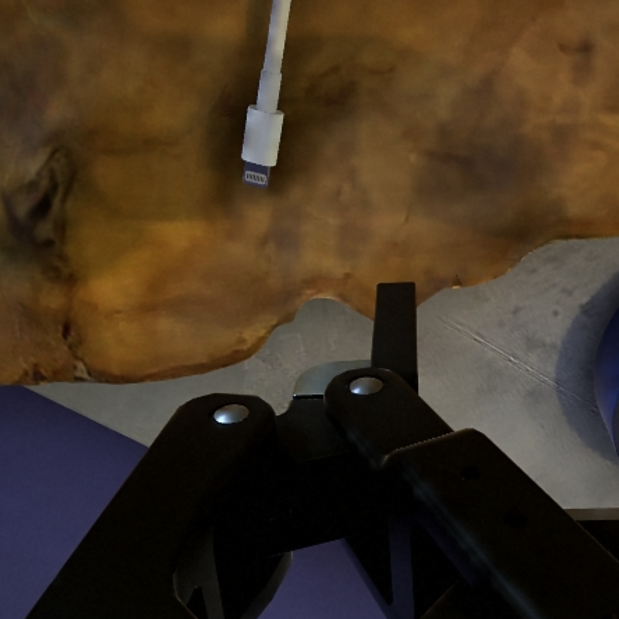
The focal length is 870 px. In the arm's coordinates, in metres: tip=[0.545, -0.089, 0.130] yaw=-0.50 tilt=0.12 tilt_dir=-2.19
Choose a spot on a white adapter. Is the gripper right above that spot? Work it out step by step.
White adapter: pixel (265, 137)
Going straight down, the gripper lands at: (539, 211)
Error right in the image ~ -0.066 m
Error up in the image ~ 0.014 m
Image right, in the arm's axes = (cos(yaw), sin(yaw)) = (cos(-0.50), sin(-0.50)) = (0.878, -0.479)
Image up, in the arm's axes = (-sin(yaw), cos(yaw)) = (0.479, 0.878)
Move = error right * image right + error up * image up = -0.066 * (0.878, -0.479) + 0.014 * (0.479, 0.878) = (-0.051, 0.044) m
New position = tip + move = (0.545, -0.089) + (-0.051, 0.044) = (0.494, -0.045) m
Distance to move = sqrt((-0.051)**2 + 0.044**2) = 0.067 m
Lined up (within 0.02 m)? 0.067 >= 0.02, so no
